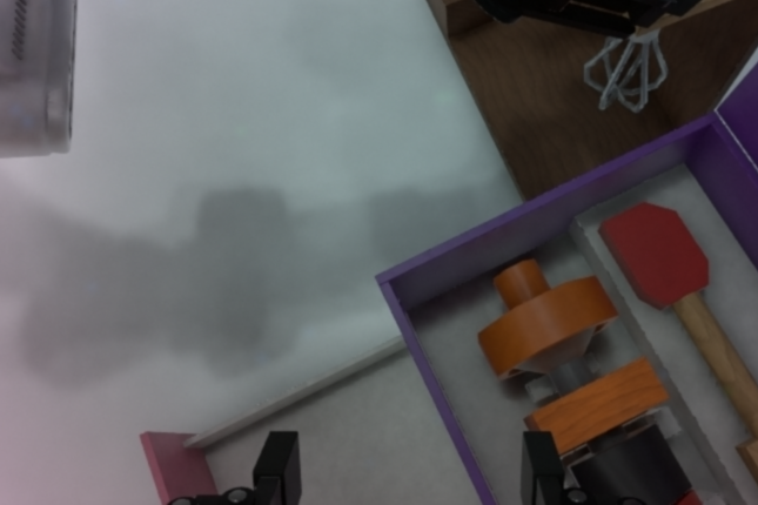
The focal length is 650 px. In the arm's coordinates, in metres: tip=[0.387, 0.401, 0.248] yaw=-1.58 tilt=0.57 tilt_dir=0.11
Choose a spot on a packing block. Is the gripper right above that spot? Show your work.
Packing block: at (590, 413)
Where the gripper would land: (447, 455)
Error right in the image: about 0.054 m
Error up in the image: about 0.014 m
Image right, in the arm's axes = (cos(yaw), sin(yaw)) = (cos(-1.58), sin(-1.58)) = (-0.009, -1.000)
Image up, in the arm's axes = (-sin(yaw), cos(yaw)) = (1.000, -0.009)
Move = error right * image right + error up * image up = 0.054 * (-0.009, -1.000) + 0.014 * (1.000, -0.009) = (0.014, -0.054) m
Target = tip + move = (0.387, 0.401) + (0.014, -0.054) = (0.401, 0.347) m
Length of the move = sqrt(0.014^2 + (-0.054)^2) = 0.056 m
Lined up (within 0.02 m)? 0.056 >= 0.02, so no
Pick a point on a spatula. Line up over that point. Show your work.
Spatula: at (666, 242)
Where the gripper would land: (447, 455)
Error right in the image: about 0.090 m
Error up in the image: about 0.080 m
Image right, in the arm's axes = (cos(yaw), sin(yaw)) = (cos(-1.58), sin(-1.58)) = (-0.009, -1.000)
Image up, in the arm's axes = (-sin(yaw), cos(yaw)) = (1.000, -0.009)
Move = error right * image right + error up * image up = 0.090 * (-0.009, -1.000) + 0.080 * (1.000, -0.009) = (0.079, -0.091) m
Target = tip + move = (0.387, 0.401) + (0.079, -0.091) = (0.466, 0.310) m
Length of the move = sqrt(0.079^2 + (-0.091)^2) = 0.121 m
Lined up to begin with (within 0.02 m)? 0.121 >= 0.02, so no
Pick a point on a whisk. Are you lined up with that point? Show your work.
Whisk: at (605, 102)
Where the gripper would land: (447, 455)
Error right in the image: about 0.079 m
Error up in the image: about 0.156 m
Image right, in the arm's axes = (cos(yaw), sin(yaw)) = (cos(-1.58), sin(-1.58)) = (-0.009, -1.000)
Image up, in the arm's axes = (-sin(yaw), cos(yaw)) = (1.000, -0.009)
Move = error right * image right + error up * image up = 0.079 * (-0.009, -1.000) + 0.156 * (1.000, -0.009) = (0.155, -0.080) m
Target = tip + move = (0.387, 0.401) + (0.155, -0.080) = (0.542, 0.321) m
Length of the move = sqrt(0.155^2 + (-0.080)^2) = 0.174 m
Lined up (within 0.02 m)? 0.174 >= 0.02, so no
